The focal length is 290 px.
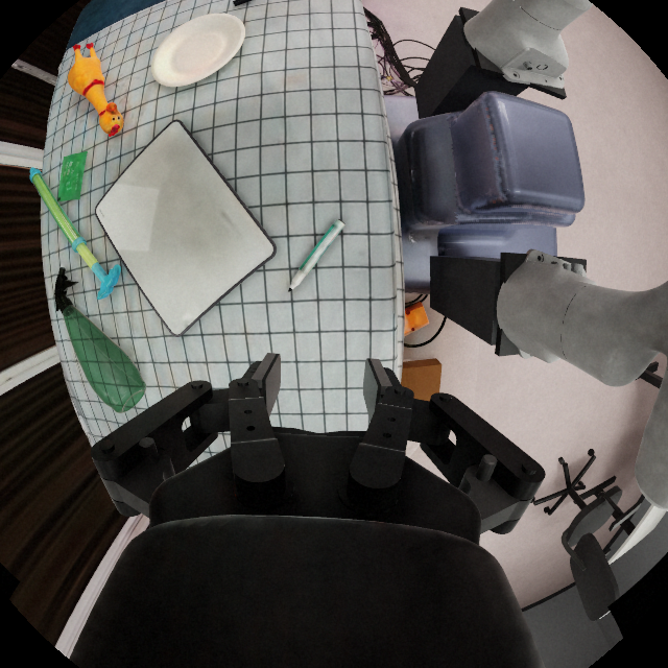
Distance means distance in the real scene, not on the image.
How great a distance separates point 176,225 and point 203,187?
0.232ft

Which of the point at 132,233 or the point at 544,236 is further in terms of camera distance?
the point at 544,236

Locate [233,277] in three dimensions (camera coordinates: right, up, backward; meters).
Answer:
(-0.146, 0.083, -0.397)

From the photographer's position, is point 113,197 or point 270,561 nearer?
point 270,561

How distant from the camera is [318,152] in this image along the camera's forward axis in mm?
355

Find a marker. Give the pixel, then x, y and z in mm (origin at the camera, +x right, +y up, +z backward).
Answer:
(315, 258), at (-25, 103, -383)

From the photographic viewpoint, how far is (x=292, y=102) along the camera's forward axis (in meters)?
0.330

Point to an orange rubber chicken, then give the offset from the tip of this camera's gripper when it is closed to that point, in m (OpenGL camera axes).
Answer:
(111,115), offset (-0.367, 0.389, -0.125)

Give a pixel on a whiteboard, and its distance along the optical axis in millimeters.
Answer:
(175,199), 362 millimeters

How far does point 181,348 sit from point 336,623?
0.489 metres

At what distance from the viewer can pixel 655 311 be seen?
0.138 m

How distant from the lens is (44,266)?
383mm

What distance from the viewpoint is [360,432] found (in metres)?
0.089

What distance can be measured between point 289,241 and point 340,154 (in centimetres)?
14.7

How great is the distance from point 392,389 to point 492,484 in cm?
5.6

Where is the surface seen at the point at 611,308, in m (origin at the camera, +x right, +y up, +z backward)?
(0.288, 0.027, -0.202)

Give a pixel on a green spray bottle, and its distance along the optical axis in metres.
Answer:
[111,368], 0.365 metres

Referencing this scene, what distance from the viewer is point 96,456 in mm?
57

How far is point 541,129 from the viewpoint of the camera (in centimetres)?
30.3

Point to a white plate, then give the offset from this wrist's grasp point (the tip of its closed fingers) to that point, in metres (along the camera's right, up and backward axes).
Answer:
(172, 63), offset (-0.276, 0.497, -0.133)

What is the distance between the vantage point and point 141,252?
382 mm

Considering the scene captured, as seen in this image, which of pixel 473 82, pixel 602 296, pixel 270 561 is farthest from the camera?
pixel 473 82
